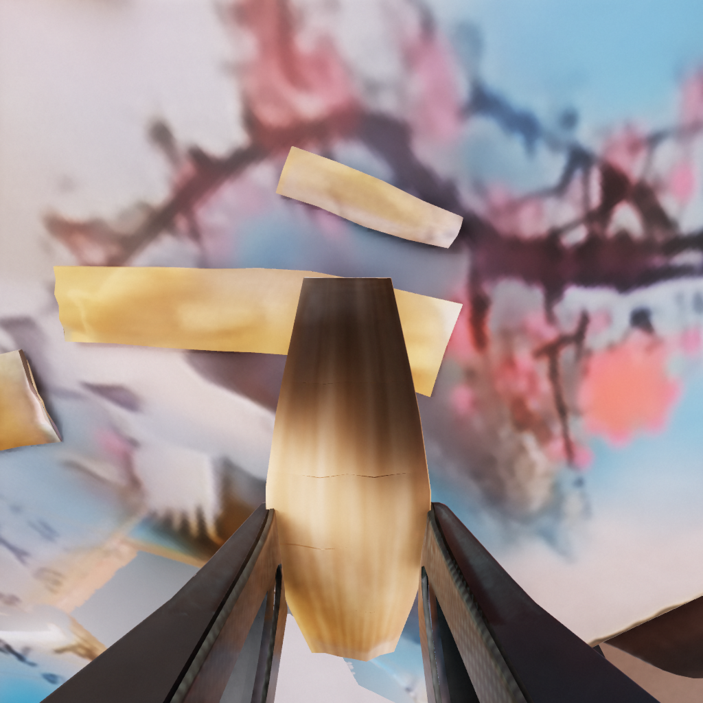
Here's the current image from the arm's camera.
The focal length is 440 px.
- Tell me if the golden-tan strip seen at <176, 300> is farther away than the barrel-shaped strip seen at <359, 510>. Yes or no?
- Yes.
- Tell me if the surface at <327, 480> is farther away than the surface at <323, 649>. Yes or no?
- No.
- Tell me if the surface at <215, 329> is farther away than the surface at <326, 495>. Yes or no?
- Yes.
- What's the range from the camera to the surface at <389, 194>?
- ~104 millimeters.
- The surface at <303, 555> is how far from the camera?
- ~93 millimeters.
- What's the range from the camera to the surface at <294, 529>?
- ~91 millimeters.
